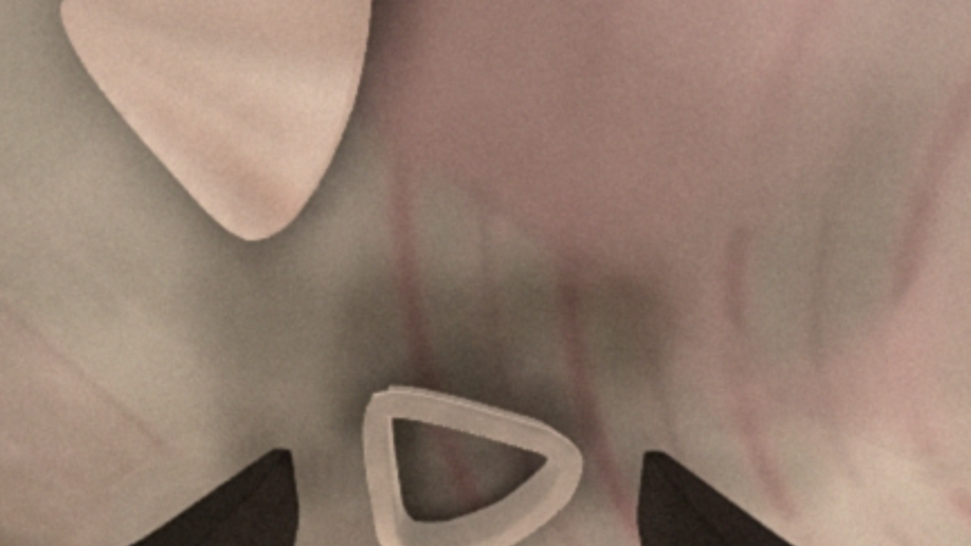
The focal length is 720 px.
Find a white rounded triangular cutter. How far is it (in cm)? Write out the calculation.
Location: (378, 457)
Edges: (366, 477), (579, 477)
Apparent size = 579 - 366 = 213 px
Real size ~ 3.5 cm
Distance from the camera = focal length * real size / apparent size = 720 * 3.5 / 213 = 11.8 cm
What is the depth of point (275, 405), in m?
0.124
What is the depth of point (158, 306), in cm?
11.7
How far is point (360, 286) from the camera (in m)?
0.114
